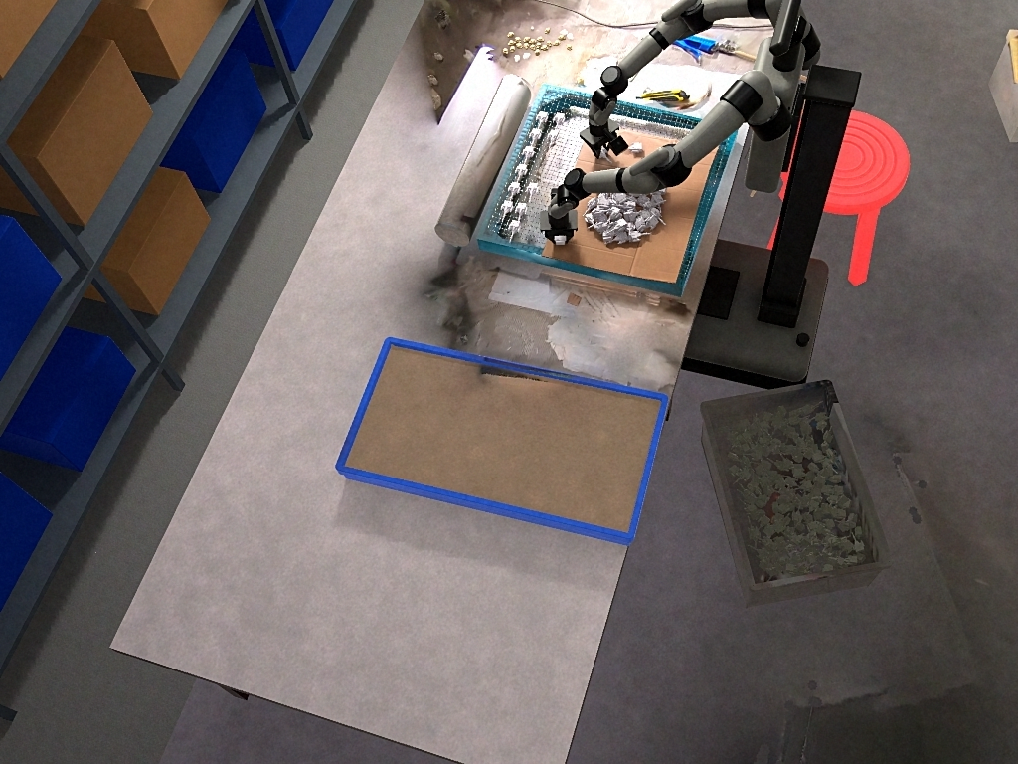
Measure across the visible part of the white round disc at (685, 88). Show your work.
Actual size ≈ 17.6 cm
Edge pixels: (651, 88), (708, 88)
Apparent size = 708 − 651 = 57 px
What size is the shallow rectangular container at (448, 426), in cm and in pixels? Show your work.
Actual size ≈ 77.8 cm
Edge pixels: (361, 401), (650, 471)
Apparent size = √((650 − 361)² + (471 − 401)²) = 297 px
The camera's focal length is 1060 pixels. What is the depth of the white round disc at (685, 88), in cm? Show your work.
Depth = focal length × actual size ÷ apparent size = 1060 × 17.6 ÷ 57 = 327.3 cm
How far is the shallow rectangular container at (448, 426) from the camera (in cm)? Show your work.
Depth = focal length × actual size ÷ apparent size = 1060 × 77.8 ÷ 297 = 277.7 cm
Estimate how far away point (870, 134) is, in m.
3.539
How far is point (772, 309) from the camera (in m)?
3.447
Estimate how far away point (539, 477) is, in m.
2.665
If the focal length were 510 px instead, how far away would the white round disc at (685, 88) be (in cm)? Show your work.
Depth = focal length × actual size ÷ apparent size = 510 × 17.6 ÷ 57 = 157.5 cm
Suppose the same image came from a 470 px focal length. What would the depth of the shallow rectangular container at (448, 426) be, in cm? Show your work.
Depth = focal length × actual size ÷ apparent size = 470 × 77.8 ÷ 297 = 123.1 cm
